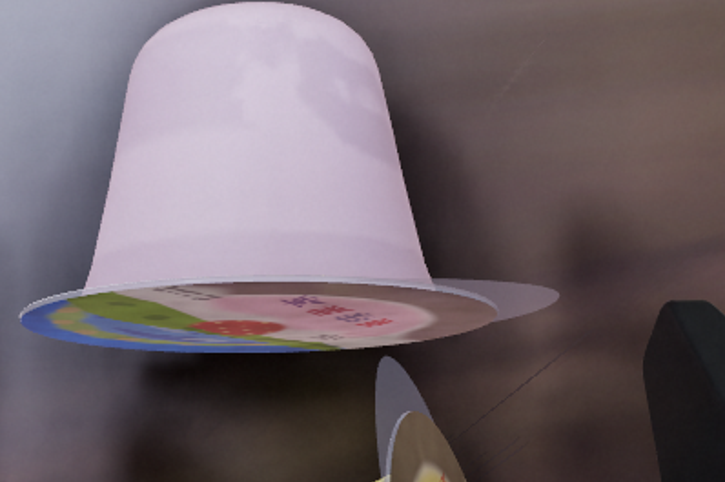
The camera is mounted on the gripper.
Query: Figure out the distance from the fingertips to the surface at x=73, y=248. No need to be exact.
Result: Approx. 4 centimeters
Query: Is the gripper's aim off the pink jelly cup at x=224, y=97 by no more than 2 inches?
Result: Yep
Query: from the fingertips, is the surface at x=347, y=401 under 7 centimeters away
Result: Yep
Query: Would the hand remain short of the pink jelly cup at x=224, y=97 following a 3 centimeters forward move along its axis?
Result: Nope
